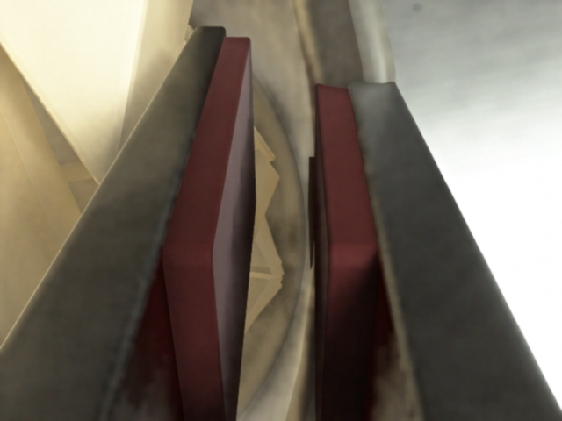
<question>distance camera the surface at (194, 23)</question>
<answer>Somewhere near 17.1 cm.</answer>
<question>Give me the range from the camera to the surface at (261, 246).</question>
<answer>About 11.5 cm.</answer>
<question>Estimate the camera's range to the surface at (121, 104).</question>
<answer>Depth: 7.1 cm.</answer>
<question>Which is the more faraway one, the surface at (131, 289) or the surface at (277, 242)?</question>
<answer>That's the surface at (277, 242).</answer>
